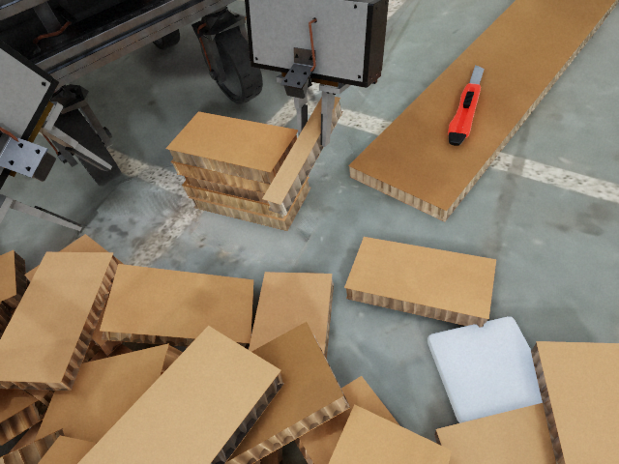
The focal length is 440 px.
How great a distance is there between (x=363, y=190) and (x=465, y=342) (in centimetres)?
29.9

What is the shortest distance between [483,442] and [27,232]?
2.562 ft

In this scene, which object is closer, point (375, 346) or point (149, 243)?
point (375, 346)

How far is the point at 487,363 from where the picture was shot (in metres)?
0.509

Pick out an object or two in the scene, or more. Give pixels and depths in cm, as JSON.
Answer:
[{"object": "narrow brown cardboard offcut", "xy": [311, 132], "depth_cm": 55.9}, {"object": "brown cardboard block", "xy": [249, 146], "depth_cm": 63.2}, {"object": "red utility knife", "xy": [467, 108], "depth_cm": 75.8}, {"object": "long brown honeycomb cardboard strip", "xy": [417, 170], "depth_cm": 70.1}]

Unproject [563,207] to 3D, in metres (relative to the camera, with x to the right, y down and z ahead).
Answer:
(0.376, -0.037, 0.650)

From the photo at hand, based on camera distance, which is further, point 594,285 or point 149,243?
point 149,243

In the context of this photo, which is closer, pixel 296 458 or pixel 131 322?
pixel 296 458

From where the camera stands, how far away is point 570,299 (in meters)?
0.561

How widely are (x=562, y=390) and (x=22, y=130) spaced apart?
567 millimetres

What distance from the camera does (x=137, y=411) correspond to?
0.396 meters

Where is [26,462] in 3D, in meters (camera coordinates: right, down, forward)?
(-0.269, 0.219, 0.417)

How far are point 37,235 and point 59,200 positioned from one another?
8.2cm

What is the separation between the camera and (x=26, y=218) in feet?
2.617

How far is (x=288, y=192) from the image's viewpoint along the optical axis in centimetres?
53.6

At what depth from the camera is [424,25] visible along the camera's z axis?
3.339 feet

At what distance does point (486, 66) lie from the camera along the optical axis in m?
0.845

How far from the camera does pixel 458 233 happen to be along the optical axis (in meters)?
0.647
